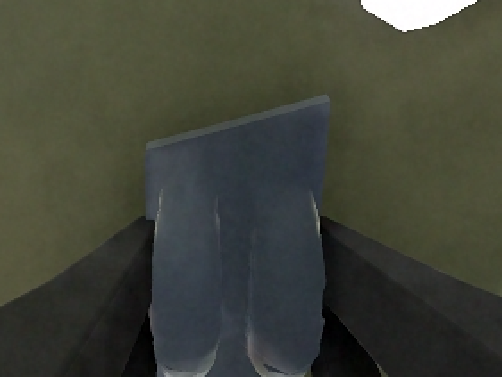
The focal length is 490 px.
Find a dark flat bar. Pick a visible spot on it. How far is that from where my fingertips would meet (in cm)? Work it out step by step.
Where the fingertips would meet: pixel (231, 250), depth ≈ 8.1 cm
Dark flat bar: pixel (224, 297), depth ≈ 8.0 cm
Ahead = object depth - fingertip depth = 8.0 - 8.1 = -0.1 cm
Right of the fingertips ≈ -0.1 cm
Down from the fingertips ≈ 0.8 cm
Distance = sqrt(ahead^2 + right^2 + down^2) = sqrt((-0.1)^2 + (-0.1)^2 + 0.8^2) = 0.8 cm
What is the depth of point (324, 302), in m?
0.07
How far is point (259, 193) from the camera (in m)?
0.07
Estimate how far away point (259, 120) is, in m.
0.07
